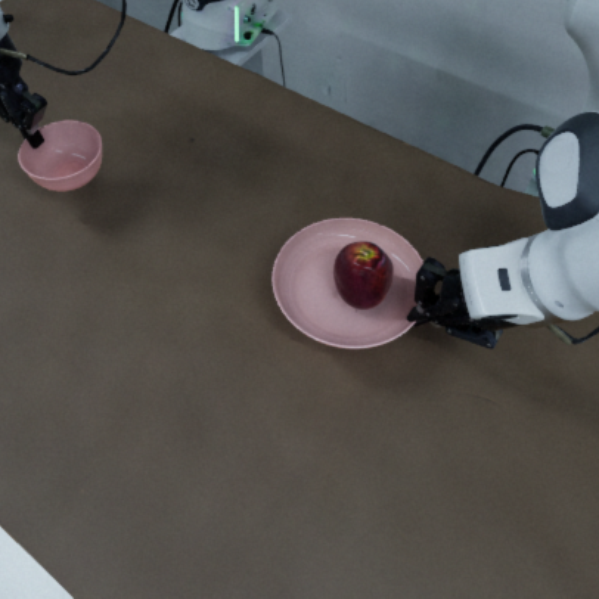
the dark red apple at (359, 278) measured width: 73 millimeters
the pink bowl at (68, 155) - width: 124 millimeters
